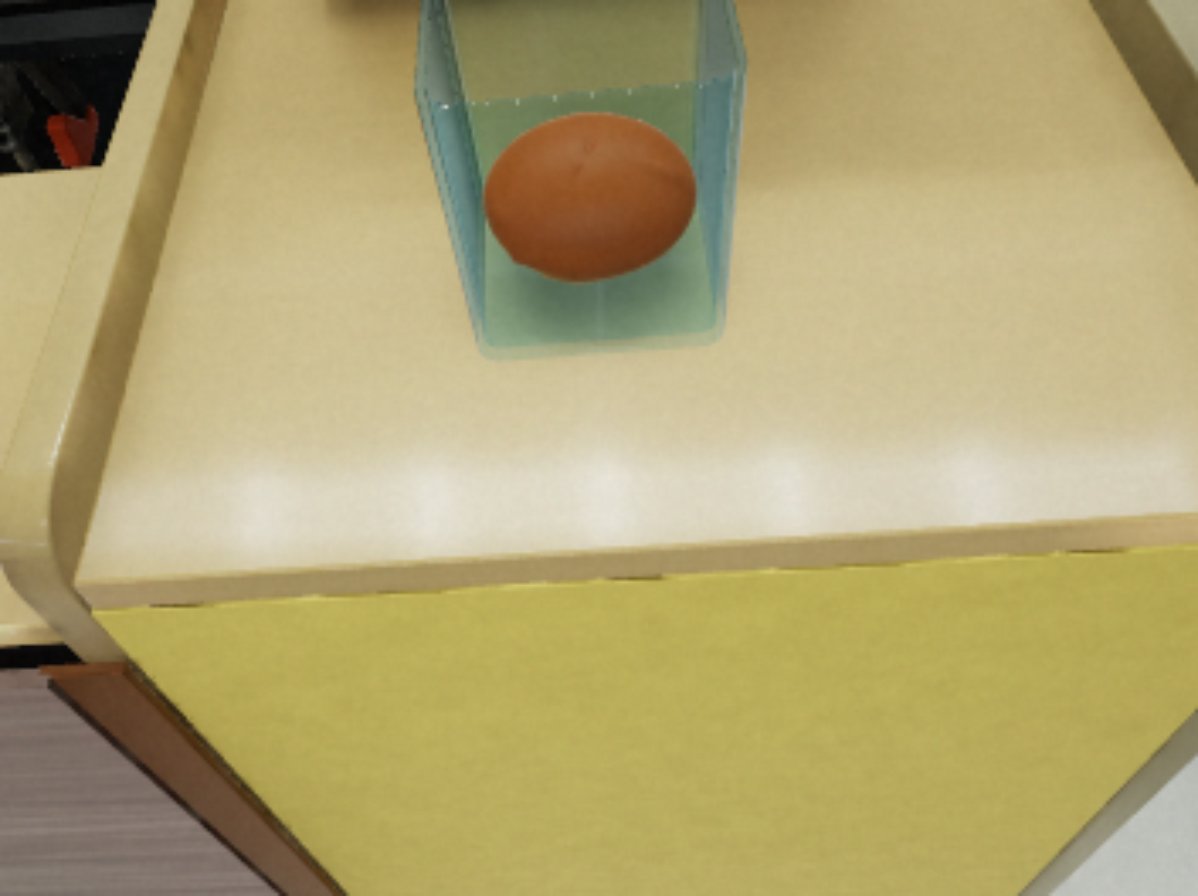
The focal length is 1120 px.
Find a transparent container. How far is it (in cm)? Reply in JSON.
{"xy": [537, 35], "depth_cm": 25.5}
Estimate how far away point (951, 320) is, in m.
0.250
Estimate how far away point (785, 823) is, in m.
0.361
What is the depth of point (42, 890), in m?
0.389
